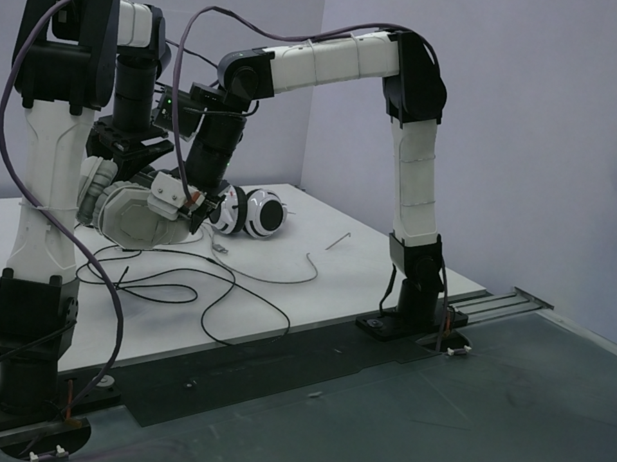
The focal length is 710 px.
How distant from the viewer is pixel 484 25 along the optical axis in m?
1.38

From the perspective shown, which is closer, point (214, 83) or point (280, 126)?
point (214, 83)

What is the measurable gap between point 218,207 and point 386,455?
727mm

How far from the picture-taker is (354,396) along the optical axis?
92.8 cm

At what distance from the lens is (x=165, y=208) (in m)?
0.91

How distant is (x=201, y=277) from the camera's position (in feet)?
4.05

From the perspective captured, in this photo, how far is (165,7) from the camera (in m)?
1.55

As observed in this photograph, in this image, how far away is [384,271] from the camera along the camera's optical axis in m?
1.38

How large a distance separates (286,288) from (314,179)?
0.69 meters

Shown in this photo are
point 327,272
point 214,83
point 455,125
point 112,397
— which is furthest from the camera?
point 455,125

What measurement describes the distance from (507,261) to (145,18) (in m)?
0.83

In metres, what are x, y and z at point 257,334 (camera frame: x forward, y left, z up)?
(1.067, 0.077, -0.156)

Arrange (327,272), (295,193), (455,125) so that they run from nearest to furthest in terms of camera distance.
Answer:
1. (327,272)
2. (455,125)
3. (295,193)

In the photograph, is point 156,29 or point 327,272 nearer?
point 156,29

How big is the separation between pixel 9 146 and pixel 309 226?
0.65m

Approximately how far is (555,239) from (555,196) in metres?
0.08

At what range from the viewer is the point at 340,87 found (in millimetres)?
1759

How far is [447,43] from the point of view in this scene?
1.47 meters

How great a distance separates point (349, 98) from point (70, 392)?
1.12 meters

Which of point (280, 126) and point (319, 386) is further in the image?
point (280, 126)

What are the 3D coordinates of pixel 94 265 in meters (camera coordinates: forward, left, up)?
(0.761, 0.230, -0.037)

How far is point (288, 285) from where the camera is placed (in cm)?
124.9

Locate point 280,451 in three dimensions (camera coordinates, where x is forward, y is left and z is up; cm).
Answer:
(79.9, 3.1, -24.9)
